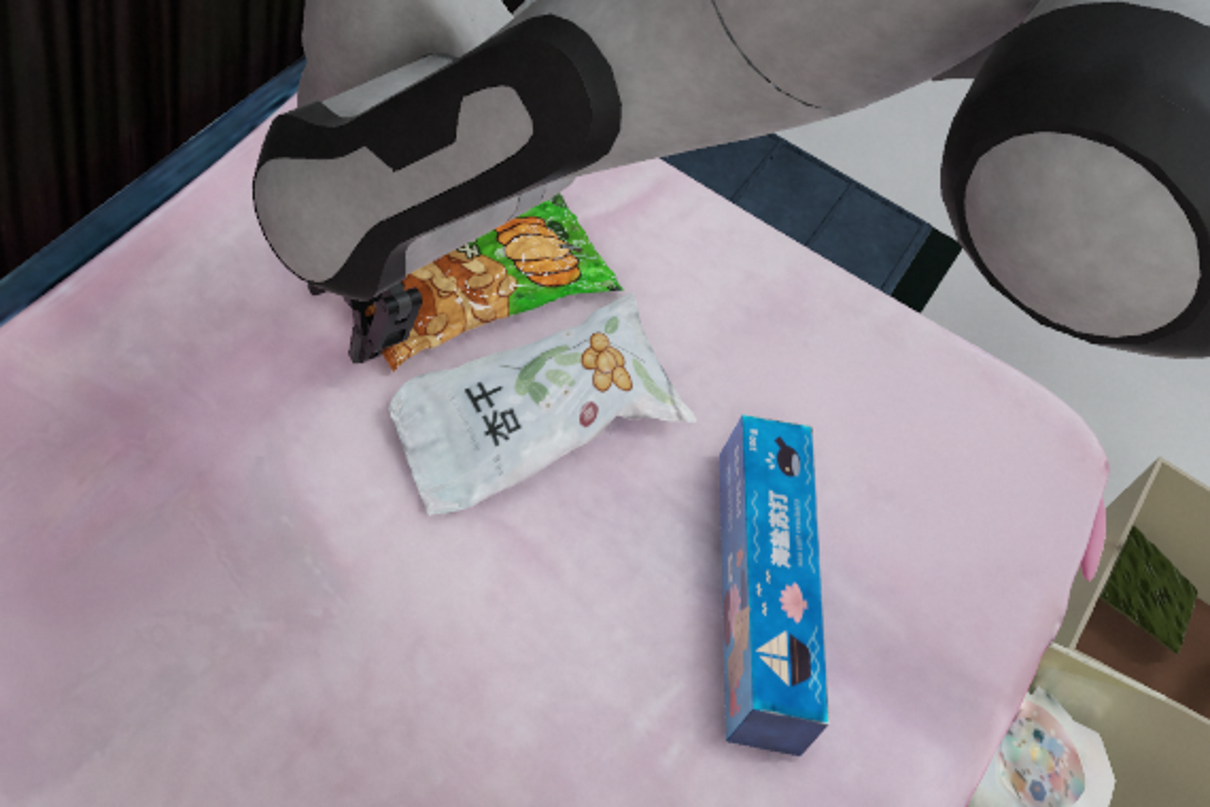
I need the length of the blue box located at 775,680. [millimeters] -> 215
